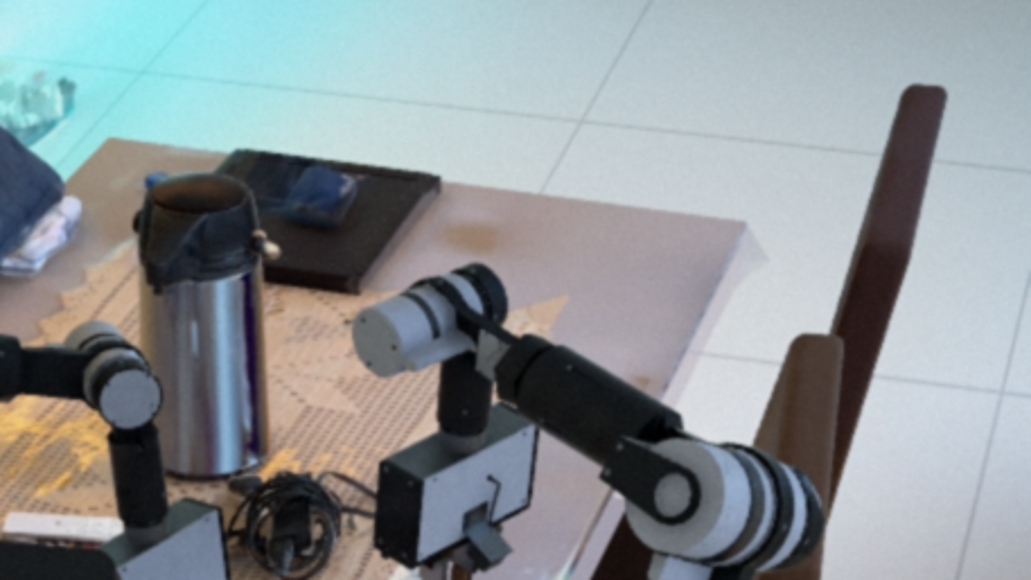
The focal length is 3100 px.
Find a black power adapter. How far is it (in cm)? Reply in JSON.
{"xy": [289, 526], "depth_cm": 297.2}
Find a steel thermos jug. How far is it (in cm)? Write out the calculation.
Pixel: (217, 362)
Opposite edges: (203, 171), (221, 480)
Apparent span = sqrt((221 - 203)**2 + (480 - 171)**2) = 310 px
Real span ~ 31.0 cm
Distance from the camera = focal length * real span / apparent span = 3100 * 31.0 / 310 = 310.0 cm
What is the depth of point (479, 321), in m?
2.326
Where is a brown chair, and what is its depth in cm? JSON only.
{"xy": [892, 206], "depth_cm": 312.6}
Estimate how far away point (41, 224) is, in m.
3.588
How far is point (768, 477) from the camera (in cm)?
211.0
